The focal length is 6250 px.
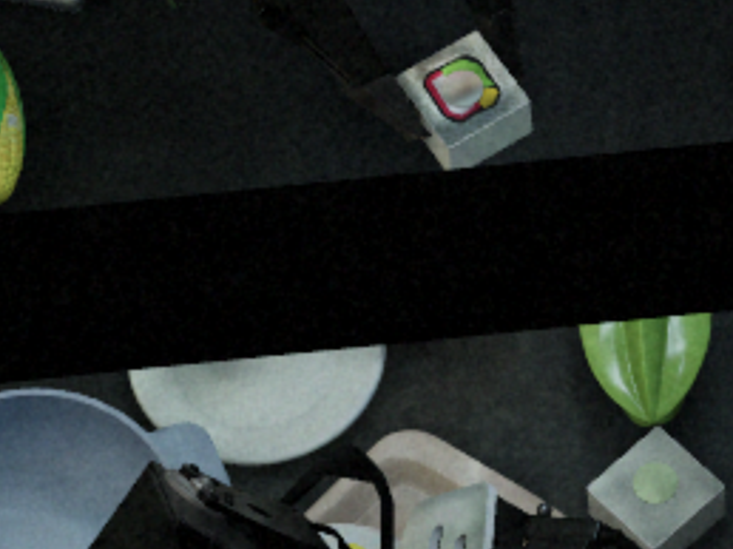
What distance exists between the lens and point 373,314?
0.98m

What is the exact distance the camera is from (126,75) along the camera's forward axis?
2488mm

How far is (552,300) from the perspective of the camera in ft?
3.21

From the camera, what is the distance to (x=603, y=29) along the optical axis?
8.140 ft

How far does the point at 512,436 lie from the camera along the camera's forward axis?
2398 millimetres

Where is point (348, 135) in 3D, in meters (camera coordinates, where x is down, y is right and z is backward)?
(-0.055, -0.007, -2.467)

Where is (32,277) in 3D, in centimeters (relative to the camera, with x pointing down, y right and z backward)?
(0.0, -5.2, -97.7)

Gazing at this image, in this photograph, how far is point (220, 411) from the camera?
7.903ft

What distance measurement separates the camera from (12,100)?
2.45 meters

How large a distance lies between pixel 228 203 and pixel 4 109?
4.827ft

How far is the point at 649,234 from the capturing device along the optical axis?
3.170 ft

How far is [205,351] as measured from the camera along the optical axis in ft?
3.21

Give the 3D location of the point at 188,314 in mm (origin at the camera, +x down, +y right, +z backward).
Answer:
(6, -28, -969)
